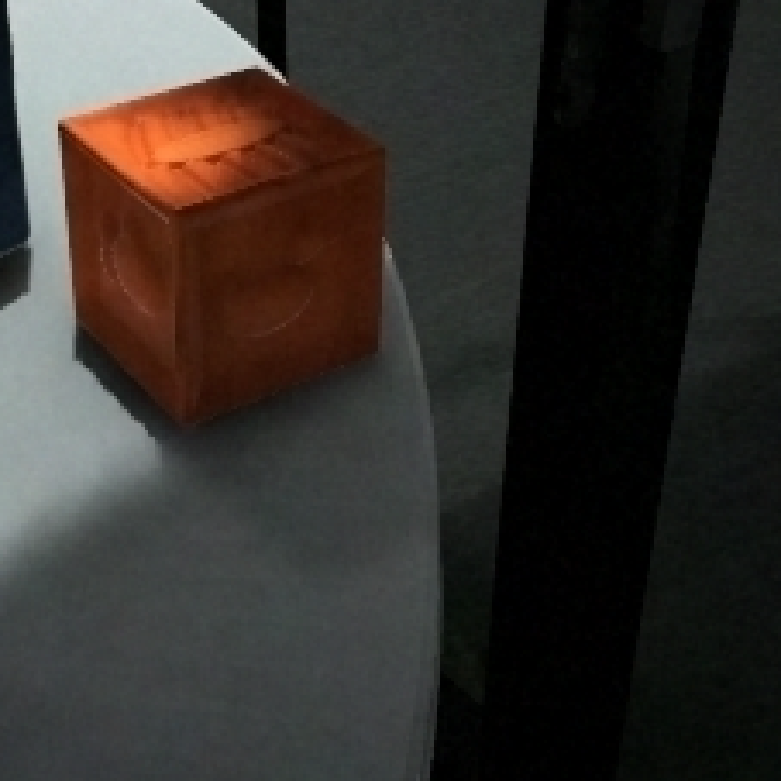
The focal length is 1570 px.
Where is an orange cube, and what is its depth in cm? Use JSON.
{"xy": [215, 263], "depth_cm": 33.0}
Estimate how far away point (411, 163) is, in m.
2.061
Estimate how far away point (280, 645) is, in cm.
28.7
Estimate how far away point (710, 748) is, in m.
1.206
